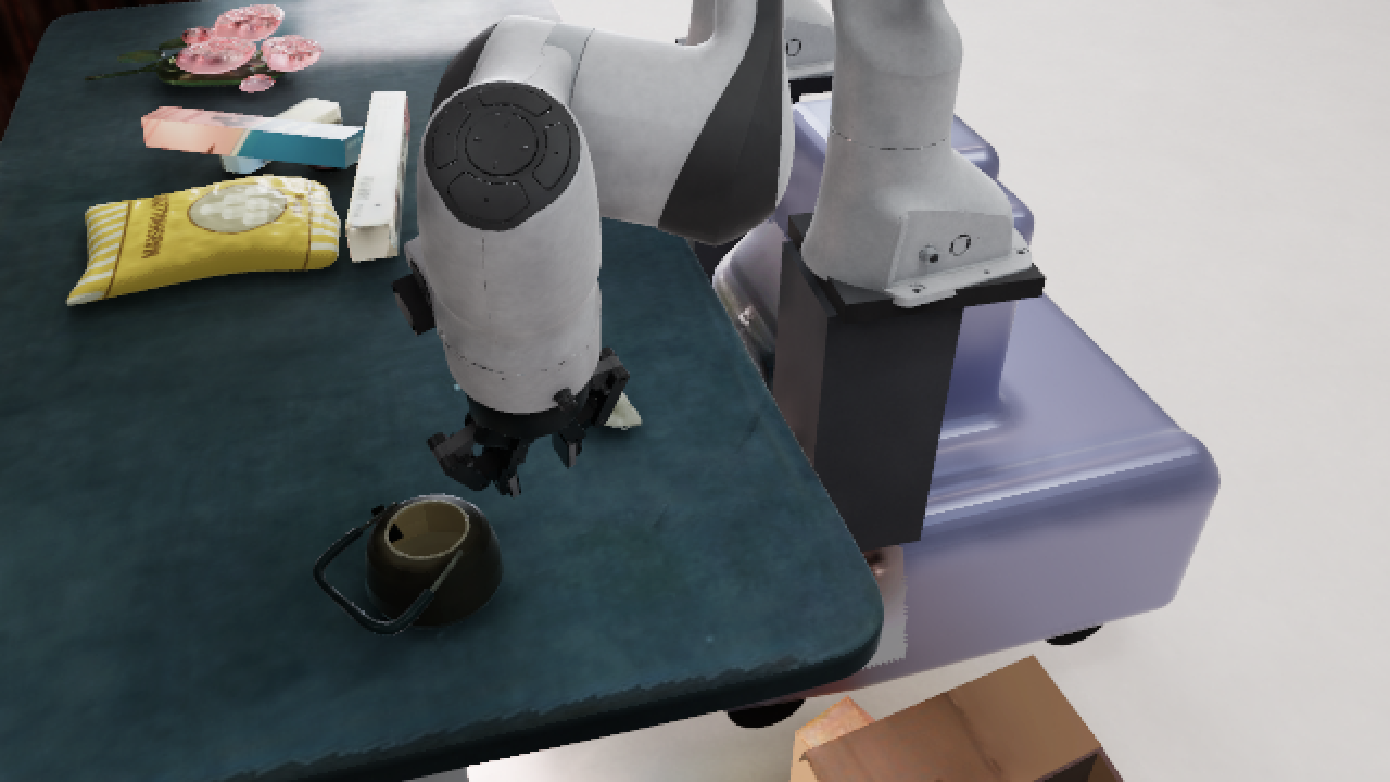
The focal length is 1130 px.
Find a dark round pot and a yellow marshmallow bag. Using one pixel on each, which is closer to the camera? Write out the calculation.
Dark round pot: pixel (437, 568), depth ≈ 73.4 cm
Yellow marshmallow bag: pixel (209, 216), depth ≈ 111.2 cm
Compare the depths: 73.4 < 111.2
Closer to the camera: dark round pot
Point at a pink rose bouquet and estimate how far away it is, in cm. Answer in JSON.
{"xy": [235, 57], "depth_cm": 137.6}
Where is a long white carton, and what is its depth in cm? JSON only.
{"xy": [372, 220], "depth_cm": 111.3}
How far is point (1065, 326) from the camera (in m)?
1.67
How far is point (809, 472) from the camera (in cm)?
88.8
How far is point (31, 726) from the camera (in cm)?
69.8
